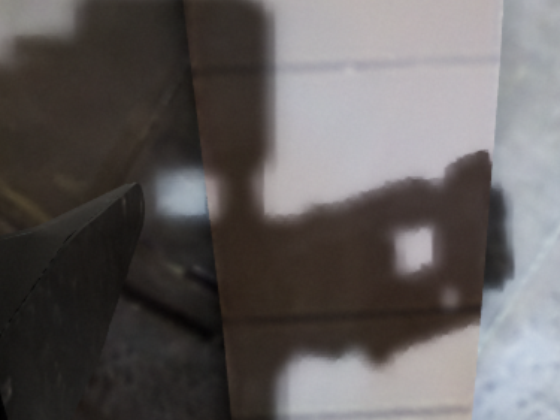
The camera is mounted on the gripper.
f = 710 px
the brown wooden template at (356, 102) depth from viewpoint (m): 0.179
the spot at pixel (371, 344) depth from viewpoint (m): 0.185
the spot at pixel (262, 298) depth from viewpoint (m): 0.186
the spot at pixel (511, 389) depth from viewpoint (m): 0.189
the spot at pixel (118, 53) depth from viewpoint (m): 0.186
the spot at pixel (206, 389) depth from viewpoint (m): 0.194
